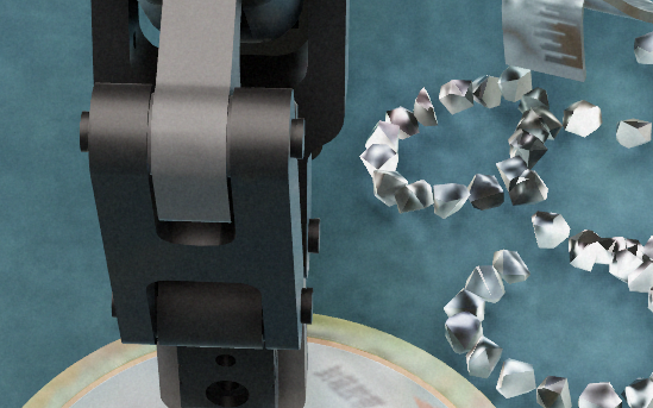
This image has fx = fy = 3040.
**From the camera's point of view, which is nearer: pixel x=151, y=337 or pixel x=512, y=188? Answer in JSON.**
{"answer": "pixel x=151, y=337"}

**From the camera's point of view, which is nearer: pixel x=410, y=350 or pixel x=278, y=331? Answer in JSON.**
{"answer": "pixel x=278, y=331"}

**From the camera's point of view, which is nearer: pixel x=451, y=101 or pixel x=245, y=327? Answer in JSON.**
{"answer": "pixel x=245, y=327"}

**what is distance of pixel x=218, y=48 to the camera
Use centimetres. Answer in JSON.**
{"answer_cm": 36.9}

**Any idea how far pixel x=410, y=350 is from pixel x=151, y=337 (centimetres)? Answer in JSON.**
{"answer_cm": 8.6}

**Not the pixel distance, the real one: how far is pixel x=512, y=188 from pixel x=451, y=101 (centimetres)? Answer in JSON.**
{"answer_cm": 2.4}

